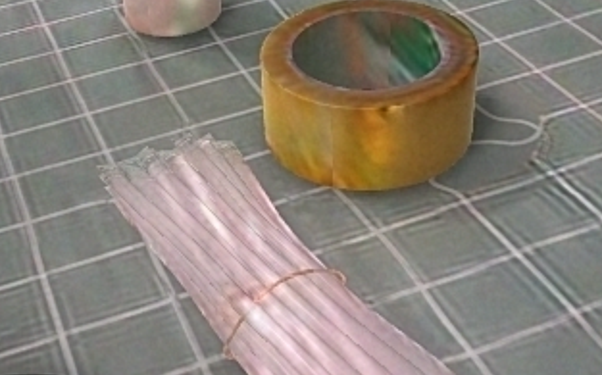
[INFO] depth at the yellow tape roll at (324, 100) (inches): 16
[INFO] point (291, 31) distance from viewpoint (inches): 18
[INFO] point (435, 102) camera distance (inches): 16
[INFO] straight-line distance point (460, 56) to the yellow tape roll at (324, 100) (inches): 3
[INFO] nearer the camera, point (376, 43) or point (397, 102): point (397, 102)
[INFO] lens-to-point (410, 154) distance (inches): 17
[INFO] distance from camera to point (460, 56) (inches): 17
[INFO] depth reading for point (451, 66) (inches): 17
